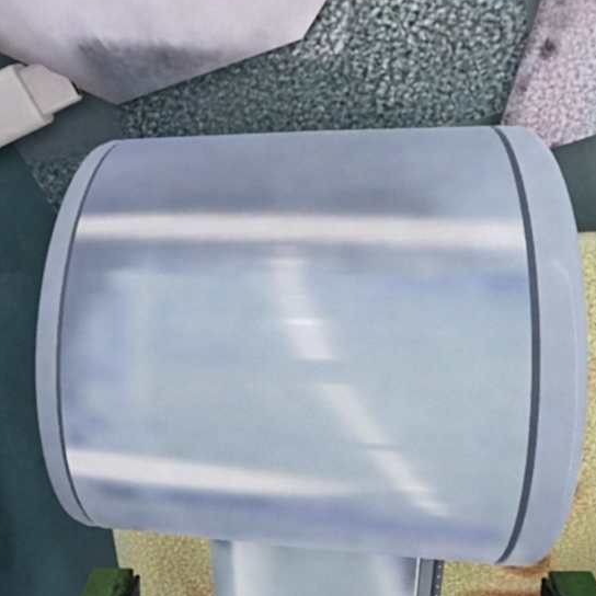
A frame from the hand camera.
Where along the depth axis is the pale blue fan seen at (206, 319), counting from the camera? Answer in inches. 3.0 in
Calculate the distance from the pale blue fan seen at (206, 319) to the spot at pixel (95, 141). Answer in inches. 2.4 in
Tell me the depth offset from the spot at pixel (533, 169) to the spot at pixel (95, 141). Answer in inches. 1.6 in
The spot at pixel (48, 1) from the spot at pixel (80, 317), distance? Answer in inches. 2.0 in
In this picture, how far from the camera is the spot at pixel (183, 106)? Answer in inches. 4.7 in
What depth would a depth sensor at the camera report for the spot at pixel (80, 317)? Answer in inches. 3.0 in
